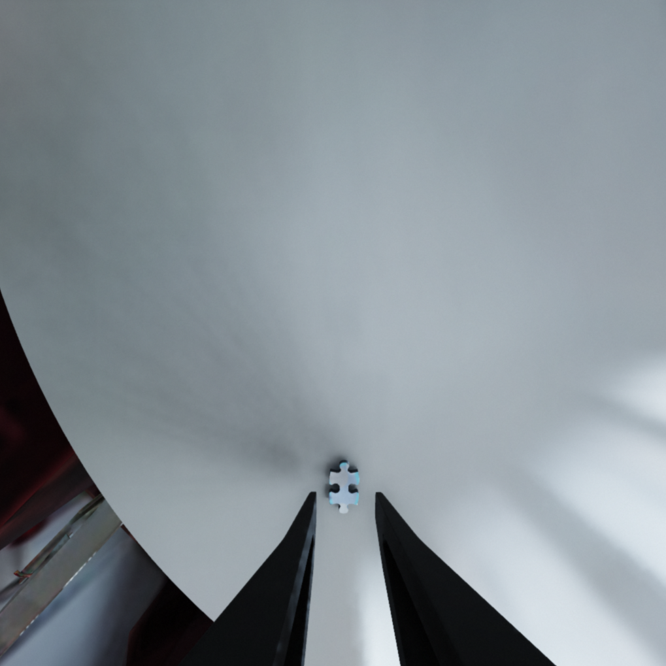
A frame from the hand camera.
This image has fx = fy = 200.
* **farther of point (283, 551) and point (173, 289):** Point (173, 289)
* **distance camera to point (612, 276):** 10 cm
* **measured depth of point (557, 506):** 11 cm
